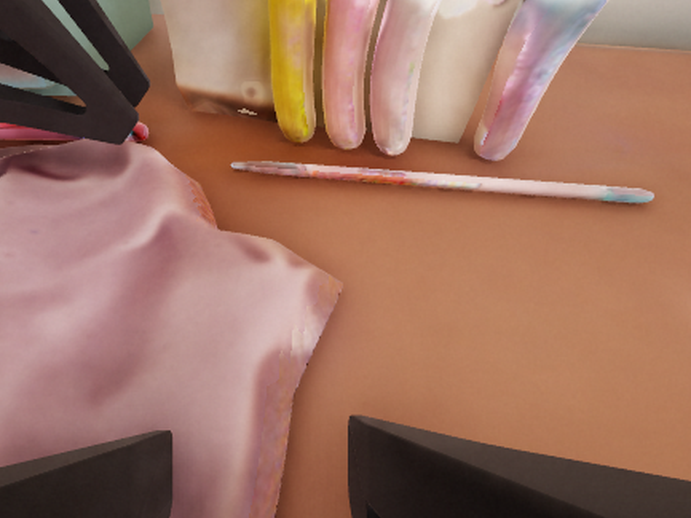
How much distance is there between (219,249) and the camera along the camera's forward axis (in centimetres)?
11.0

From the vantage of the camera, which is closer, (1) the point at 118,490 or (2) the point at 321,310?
(1) the point at 118,490

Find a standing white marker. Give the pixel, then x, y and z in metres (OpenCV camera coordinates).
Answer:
(402, 31), at (0.018, -0.082, 0.128)

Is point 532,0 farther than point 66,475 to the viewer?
Yes

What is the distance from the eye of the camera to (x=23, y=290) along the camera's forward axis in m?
0.084

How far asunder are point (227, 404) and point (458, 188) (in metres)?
0.129

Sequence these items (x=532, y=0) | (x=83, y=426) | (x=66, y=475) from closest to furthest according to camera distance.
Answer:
(x=66, y=475), (x=83, y=426), (x=532, y=0)

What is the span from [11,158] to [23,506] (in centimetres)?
15.2

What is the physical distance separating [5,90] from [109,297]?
7.4cm

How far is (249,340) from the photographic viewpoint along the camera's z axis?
9.1cm

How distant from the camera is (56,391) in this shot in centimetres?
7.1

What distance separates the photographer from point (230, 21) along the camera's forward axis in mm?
150

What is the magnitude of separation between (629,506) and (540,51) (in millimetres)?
155

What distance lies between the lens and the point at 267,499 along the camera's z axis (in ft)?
0.242

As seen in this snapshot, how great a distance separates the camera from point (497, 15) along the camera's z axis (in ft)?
0.479

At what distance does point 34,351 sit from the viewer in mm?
74

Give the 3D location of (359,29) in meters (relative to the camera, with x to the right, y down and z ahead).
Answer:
(0.003, -0.086, 0.130)

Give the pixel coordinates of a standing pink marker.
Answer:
(342,94)

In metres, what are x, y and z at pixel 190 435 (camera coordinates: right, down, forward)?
(-0.036, 0.040, 0.074)
